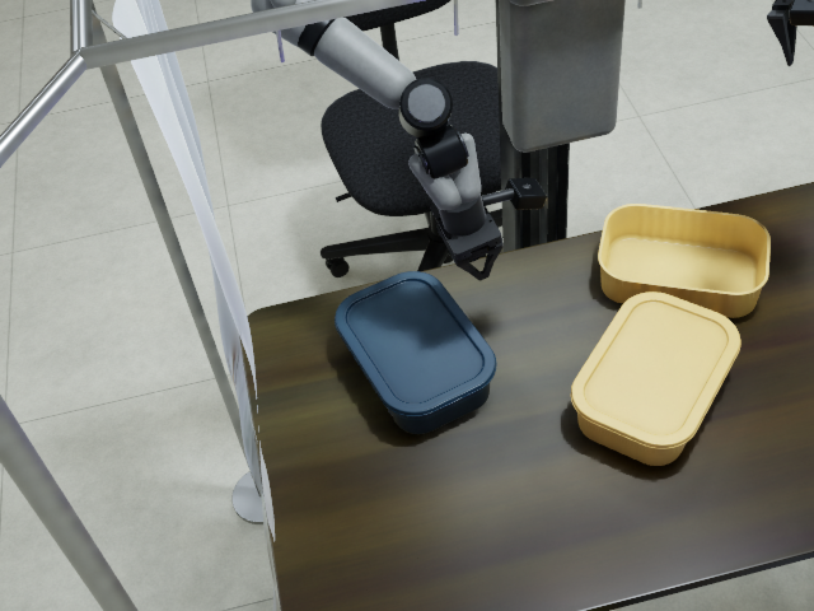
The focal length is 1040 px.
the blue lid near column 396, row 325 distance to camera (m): 1.50
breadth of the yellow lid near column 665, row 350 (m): 0.17
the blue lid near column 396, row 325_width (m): 0.17
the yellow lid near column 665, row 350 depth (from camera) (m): 1.43
